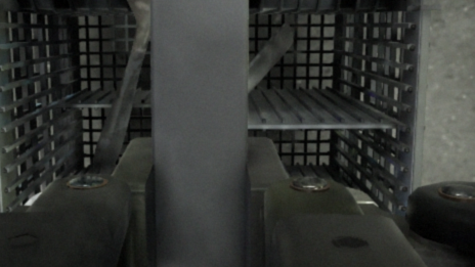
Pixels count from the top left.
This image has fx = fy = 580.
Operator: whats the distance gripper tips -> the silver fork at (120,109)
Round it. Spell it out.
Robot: Thirteen centimetres
